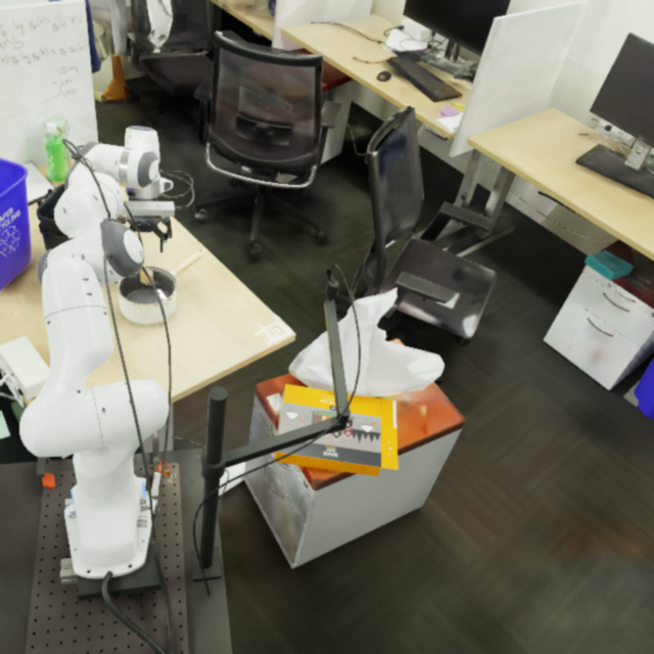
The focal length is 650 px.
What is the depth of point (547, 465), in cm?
270.8
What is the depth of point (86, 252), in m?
1.26
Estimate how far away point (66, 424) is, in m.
1.12
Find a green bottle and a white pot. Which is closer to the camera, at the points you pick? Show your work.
Green bottle: pixel (60, 170), depth ≈ 226.9 cm
White pot: pixel (138, 311), depth ≈ 184.3 cm
Depths: 184.3 < 226.9
Closer: white pot
